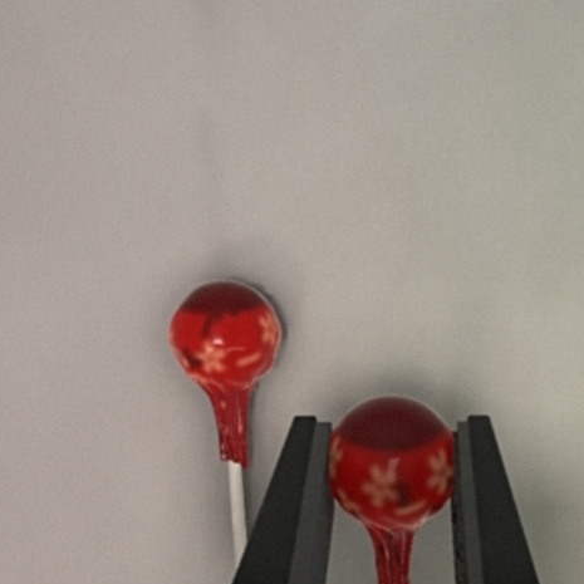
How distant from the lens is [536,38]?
10.75 inches

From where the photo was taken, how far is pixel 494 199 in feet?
0.91

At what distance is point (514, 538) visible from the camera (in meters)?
0.17

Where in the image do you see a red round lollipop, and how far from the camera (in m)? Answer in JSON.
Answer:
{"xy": [406, 475], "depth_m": 0.203}

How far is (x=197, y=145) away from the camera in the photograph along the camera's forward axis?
284 mm

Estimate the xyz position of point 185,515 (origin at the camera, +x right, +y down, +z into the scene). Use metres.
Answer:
(-0.027, 0.057, 0.290)

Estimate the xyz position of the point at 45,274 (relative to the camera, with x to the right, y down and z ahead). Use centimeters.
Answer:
(-6.0, -0.4, 29.0)

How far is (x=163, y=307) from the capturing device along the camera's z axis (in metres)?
0.29

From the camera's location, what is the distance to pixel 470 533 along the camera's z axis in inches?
7.03

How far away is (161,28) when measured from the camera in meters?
0.28

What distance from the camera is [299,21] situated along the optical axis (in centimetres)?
27.9

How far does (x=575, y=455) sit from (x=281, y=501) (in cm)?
11.5

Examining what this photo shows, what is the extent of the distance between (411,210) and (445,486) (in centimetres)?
9.1

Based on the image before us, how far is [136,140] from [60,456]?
82mm

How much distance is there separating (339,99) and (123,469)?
10.7 centimetres
